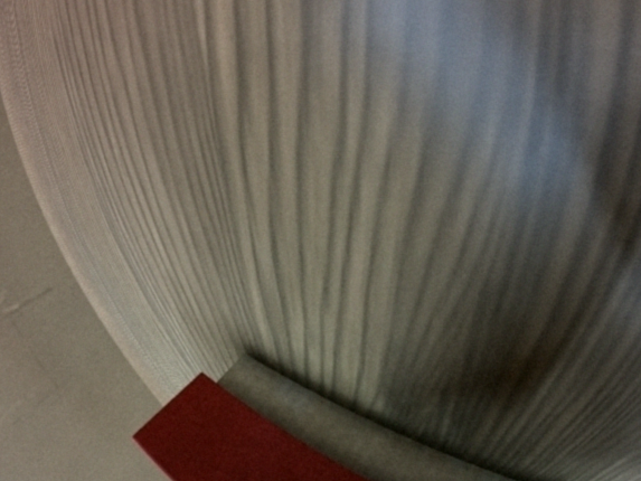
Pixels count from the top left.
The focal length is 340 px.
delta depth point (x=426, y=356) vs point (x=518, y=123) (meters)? around 0.039 meters
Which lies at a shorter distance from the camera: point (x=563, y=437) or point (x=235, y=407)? point (x=563, y=437)
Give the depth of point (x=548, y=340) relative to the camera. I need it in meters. around 0.061 meters
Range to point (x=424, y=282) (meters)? around 0.073 meters
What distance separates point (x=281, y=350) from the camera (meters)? around 0.129 meters
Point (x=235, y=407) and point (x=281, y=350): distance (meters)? around 0.029 meters
